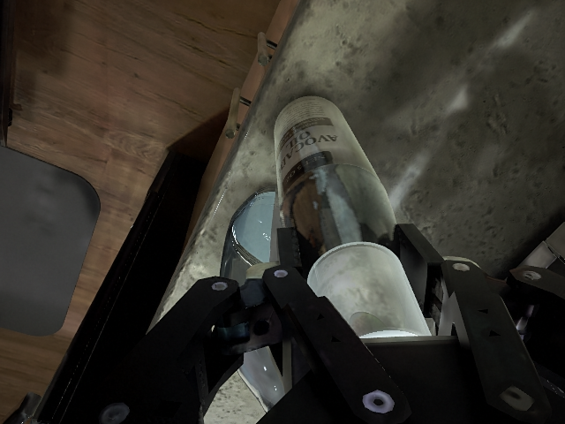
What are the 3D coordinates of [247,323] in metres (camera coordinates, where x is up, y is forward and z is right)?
(-0.033, 0.120, -0.010)

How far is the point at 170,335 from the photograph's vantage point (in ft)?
0.32

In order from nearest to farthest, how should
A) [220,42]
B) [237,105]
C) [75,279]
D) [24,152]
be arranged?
[237,105]
[220,42]
[24,152]
[75,279]

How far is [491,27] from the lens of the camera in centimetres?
26.7

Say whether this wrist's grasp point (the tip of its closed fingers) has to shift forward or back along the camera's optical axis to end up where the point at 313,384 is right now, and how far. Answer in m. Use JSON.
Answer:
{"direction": "back", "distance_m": 0.086}

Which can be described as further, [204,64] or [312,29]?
[204,64]

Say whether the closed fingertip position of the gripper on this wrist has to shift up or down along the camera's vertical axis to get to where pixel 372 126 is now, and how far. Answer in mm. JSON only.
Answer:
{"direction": "up", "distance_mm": 78}

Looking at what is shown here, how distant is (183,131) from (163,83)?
0.14m

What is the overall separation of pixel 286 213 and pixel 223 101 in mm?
1030

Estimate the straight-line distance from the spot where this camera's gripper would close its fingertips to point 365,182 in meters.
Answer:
0.03

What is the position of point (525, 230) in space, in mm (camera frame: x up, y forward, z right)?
(-16, 352, 213)

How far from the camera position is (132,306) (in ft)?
2.18

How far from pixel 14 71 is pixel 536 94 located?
123.2 centimetres

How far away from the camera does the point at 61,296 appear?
145.9 cm

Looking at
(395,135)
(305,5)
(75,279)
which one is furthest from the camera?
(75,279)

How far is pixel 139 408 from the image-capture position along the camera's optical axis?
7.6 cm

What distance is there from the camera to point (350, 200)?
15.6cm

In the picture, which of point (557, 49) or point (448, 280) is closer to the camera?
point (448, 280)

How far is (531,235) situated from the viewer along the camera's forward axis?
355 mm

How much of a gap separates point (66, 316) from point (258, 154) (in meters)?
1.52

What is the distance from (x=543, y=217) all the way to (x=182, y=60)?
0.98 m

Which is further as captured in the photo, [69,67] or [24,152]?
[24,152]

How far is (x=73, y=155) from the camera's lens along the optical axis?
3.946 feet

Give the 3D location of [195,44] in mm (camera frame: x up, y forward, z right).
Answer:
(444, 1064, -231)

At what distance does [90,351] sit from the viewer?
57.5 centimetres

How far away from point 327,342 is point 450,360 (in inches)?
1.14

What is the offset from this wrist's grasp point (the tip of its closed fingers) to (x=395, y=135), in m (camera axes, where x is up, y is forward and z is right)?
(0.072, 0.130, 0.059)
